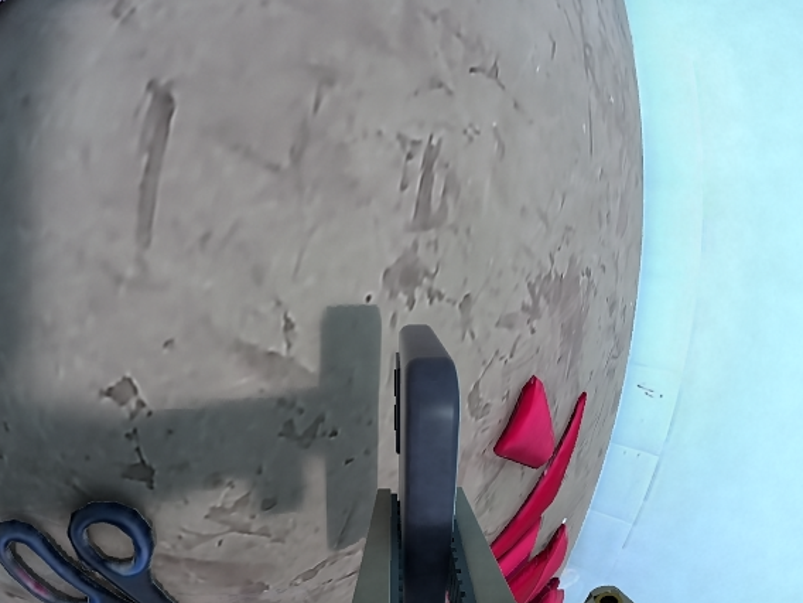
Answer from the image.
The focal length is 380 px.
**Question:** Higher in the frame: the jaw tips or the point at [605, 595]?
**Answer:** In the frame, the jaw tips appear higher than the point at [605, 595].

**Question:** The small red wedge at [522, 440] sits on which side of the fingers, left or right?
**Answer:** To line up with the small red wedge at [522, 440], the gripper must shift right.

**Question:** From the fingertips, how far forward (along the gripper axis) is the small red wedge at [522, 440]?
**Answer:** For the fingertips to be even with the small red wedge at [522, 440], the arm must advance 0.248 metres.

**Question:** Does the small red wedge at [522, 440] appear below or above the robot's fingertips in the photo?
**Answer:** The small red wedge at [522, 440] appears above the robot's fingertips in the photo.

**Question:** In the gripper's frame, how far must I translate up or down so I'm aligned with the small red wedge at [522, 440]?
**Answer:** The gripper's vertical error to the small red wedge at [522, 440], expressed in its own frame, is 0.104 metres down.

